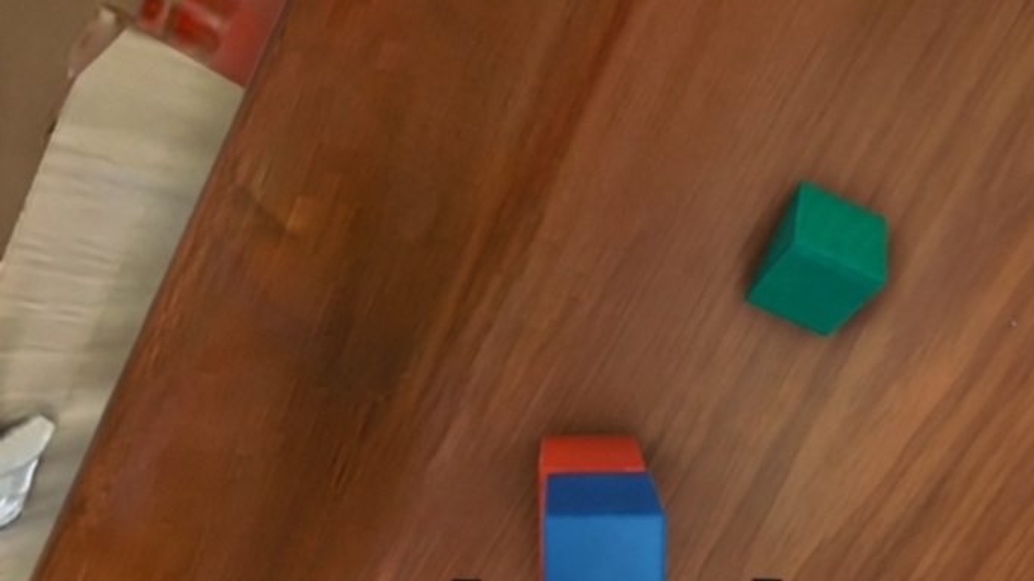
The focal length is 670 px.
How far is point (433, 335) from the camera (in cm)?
20.5
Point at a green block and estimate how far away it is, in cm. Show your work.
Pixel: (812, 242)
Opposite edges: (798, 325), (854, 204)
Size in the image = sqrt((854 - 798)^2 + (325 - 204)^2) = 133 px
True size: about 3.9 cm
Distance = focal length * true size / size in the image = 670 * 3.9 / 133 = 19.6 cm
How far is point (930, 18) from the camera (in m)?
0.193
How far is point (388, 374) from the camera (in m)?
0.207
